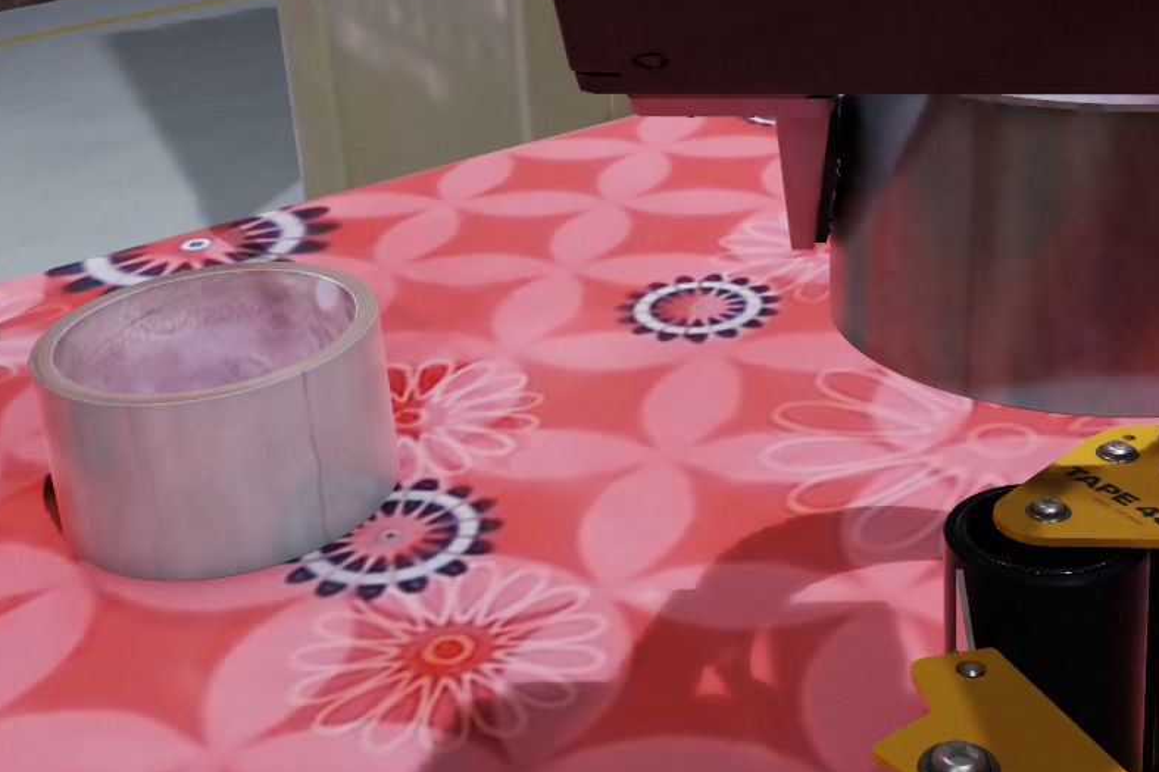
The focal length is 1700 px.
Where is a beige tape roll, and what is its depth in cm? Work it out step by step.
Position in the image: (234, 410)
Edges: (47, 455), (389, 387)
Size in the image = √((389 − 47)² + (455 − 387)²) = 349 px
True size ≈ 8.4 cm
Distance from the camera = focal length × true size / size in the image = 1700 × 8.4 / 349 = 40.9 cm
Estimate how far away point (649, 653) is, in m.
0.370
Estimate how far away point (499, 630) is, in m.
0.382
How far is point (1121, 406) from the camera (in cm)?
25.4
